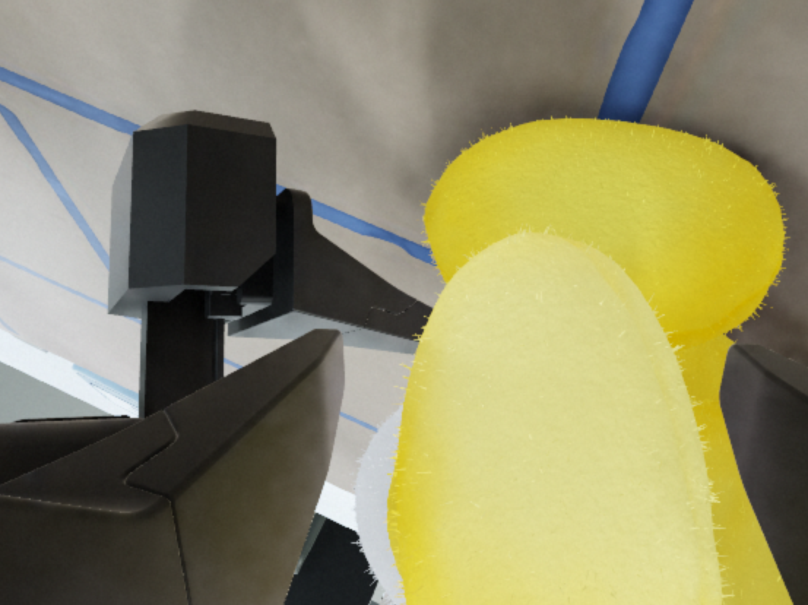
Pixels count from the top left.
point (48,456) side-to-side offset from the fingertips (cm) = 9.1 to the left
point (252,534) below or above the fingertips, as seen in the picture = below
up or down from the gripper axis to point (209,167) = up
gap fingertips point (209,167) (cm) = 8.3
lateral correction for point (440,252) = left
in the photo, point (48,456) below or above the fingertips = below
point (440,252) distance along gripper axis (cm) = 6.0
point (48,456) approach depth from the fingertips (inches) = 0.6
